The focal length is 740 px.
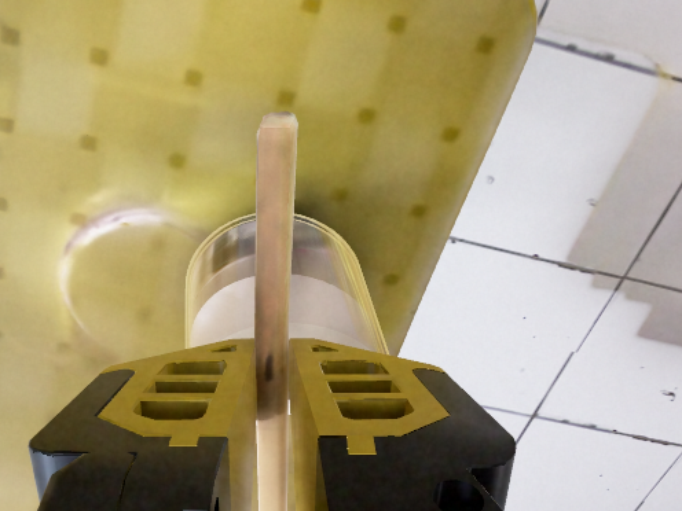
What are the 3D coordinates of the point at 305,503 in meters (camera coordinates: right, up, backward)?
(-0.006, -0.040, -0.120)

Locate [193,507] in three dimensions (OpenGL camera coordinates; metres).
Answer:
(-0.016, -0.027, -0.078)

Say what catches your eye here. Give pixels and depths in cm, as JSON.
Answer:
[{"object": "wooden stick", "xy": [277, 286], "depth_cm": 13.9}]

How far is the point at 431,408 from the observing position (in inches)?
4.29

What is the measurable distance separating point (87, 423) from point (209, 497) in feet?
0.09

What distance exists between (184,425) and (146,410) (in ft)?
0.05

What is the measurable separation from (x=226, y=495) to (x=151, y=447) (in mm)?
12

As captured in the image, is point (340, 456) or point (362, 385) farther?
point (362, 385)

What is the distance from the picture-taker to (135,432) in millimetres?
96

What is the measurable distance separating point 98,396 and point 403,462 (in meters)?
0.05

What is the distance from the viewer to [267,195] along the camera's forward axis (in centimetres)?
12.9

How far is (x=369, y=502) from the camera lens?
0.09 meters

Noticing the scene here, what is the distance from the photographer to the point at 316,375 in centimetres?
12.5

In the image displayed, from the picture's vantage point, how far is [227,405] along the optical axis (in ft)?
0.35

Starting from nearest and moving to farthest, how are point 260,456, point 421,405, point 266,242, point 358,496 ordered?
point 358,496 → point 421,405 → point 266,242 → point 260,456

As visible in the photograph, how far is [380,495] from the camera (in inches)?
3.45

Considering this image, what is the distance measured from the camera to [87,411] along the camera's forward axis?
0.339 feet

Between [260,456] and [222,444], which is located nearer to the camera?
[222,444]
